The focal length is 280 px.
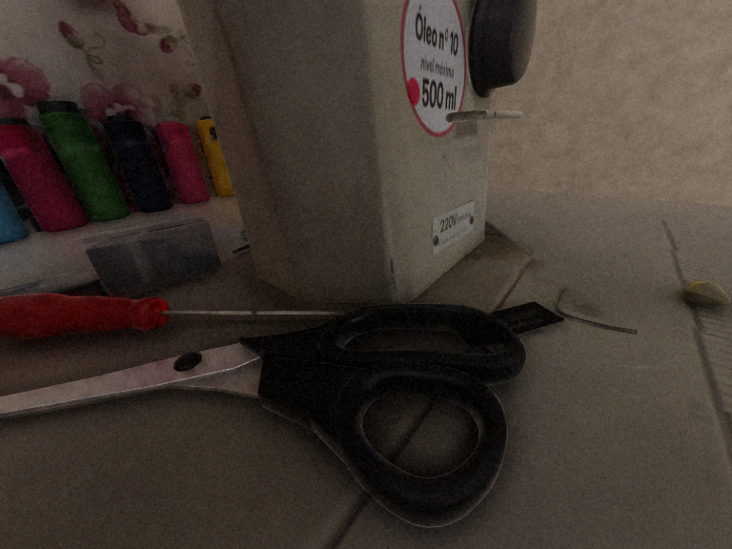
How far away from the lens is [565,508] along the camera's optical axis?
0.213ft

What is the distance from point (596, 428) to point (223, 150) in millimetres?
185

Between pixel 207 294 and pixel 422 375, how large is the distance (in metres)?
0.134

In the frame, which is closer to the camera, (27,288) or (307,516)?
(307,516)

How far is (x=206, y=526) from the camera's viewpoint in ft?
0.214

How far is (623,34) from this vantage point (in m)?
1.076

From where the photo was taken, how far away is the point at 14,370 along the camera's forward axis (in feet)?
0.376

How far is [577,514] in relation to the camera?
0.210 ft

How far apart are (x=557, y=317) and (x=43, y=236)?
0.450 metres

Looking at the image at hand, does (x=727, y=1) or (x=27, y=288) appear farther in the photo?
(x=727, y=1)

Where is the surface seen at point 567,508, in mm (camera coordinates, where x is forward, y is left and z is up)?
(65, -47, -55)

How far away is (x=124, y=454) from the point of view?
0.267 ft

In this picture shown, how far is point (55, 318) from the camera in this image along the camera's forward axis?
0.122 m

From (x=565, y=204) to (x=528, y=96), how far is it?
1420 millimetres

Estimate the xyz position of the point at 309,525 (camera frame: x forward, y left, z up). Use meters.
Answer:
(0.064, 0.013, -0.058)

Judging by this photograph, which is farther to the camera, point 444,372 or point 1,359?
point 1,359

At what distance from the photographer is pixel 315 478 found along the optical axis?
0.240ft
